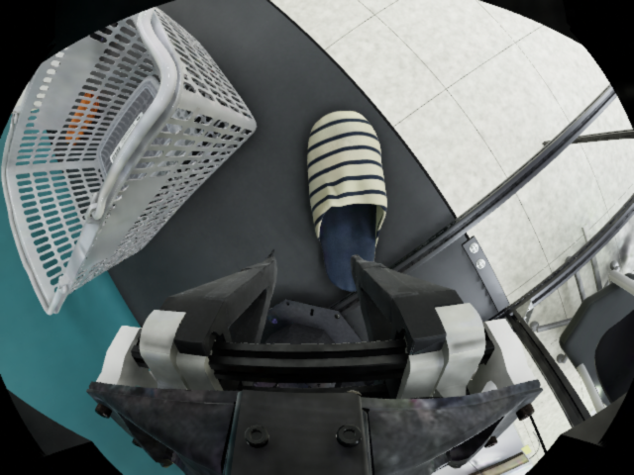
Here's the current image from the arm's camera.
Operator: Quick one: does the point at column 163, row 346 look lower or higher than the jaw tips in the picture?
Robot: In the picture, the point at column 163, row 346 appears lower than the jaw tips.
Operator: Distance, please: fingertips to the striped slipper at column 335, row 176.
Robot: The straight-line distance between the gripper tips and the striped slipper at column 335, row 176 is 20.2 cm.
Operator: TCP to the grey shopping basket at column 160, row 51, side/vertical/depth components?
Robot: To touch the grey shopping basket, the robot must shift its gripper 10.8 cm to the left, 13.8 cm up and 5.5 cm forward.
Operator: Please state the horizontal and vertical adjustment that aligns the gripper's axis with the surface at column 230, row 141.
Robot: In the wrist camera view, aligning the jaws with the surface at column 230, row 141 takes a move of 11.5 cm to the left and 3.8 cm up.
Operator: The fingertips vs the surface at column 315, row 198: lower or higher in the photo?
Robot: The fingertips are lower in the photo.
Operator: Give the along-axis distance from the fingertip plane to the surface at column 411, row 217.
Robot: The approach depth from the fingertips to the surface at column 411, row 217 is about 21.0 cm.
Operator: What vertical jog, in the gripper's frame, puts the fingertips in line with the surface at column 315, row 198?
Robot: For the arm to point straight at the surface at column 315, row 198, its up/down shift in the gripper frame is 4.1 cm down.
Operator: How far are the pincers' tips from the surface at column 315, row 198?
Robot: Measured at the fingertips, my distance to the surface at column 315, row 198 is 21.6 cm.
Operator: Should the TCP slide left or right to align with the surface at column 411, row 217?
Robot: Relative to the end effector, the surface at column 411, row 217 falls on the right.
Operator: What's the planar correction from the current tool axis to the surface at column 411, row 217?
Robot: In the gripper's frame, pointing the fingers straight at the surface at column 411, row 217 calls for a shift of 13.5 cm to the right and 6.6 cm down.
